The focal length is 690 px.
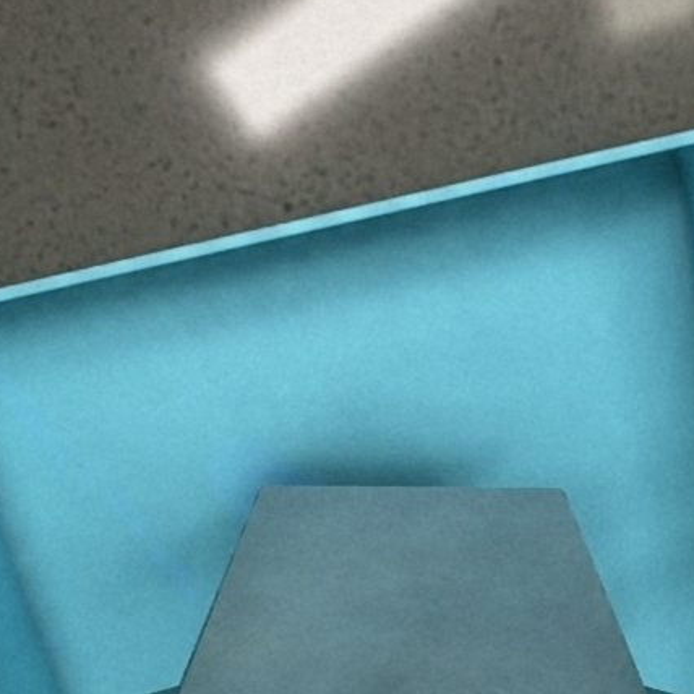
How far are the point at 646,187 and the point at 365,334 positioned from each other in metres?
0.092

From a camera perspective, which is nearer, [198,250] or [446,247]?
[198,250]

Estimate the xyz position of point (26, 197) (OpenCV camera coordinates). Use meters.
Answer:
(-0.095, -0.045, 0.211)

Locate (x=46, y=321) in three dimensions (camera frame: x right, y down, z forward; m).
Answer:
(-0.090, -0.008, 0.218)

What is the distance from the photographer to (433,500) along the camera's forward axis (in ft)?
0.430

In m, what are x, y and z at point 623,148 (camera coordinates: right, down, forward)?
(0.041, -0.029, 0.097)

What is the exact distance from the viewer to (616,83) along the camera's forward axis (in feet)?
0.605

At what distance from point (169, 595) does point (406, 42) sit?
0.190 metres

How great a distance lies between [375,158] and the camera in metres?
0.197

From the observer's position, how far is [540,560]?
11.3 cm

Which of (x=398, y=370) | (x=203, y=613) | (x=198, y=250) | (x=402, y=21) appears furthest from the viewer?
(x=203, y=613)

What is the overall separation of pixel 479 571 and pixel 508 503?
0.021m

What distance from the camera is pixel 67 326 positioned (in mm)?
217

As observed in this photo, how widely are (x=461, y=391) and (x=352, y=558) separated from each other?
10.3cm

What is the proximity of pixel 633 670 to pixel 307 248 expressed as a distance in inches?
5.55

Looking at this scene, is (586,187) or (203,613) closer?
(586,187)

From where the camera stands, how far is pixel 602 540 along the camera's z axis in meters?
0.221

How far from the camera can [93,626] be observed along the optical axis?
0.247 m

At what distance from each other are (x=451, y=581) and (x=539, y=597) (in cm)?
1.3

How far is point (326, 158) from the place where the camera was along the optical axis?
0.653 ft

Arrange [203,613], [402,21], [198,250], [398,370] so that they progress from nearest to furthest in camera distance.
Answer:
[198,250] → [402,21] → [398,370] → [203,613]

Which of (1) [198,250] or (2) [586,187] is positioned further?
(2) [586,187]

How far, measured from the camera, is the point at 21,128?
206mm
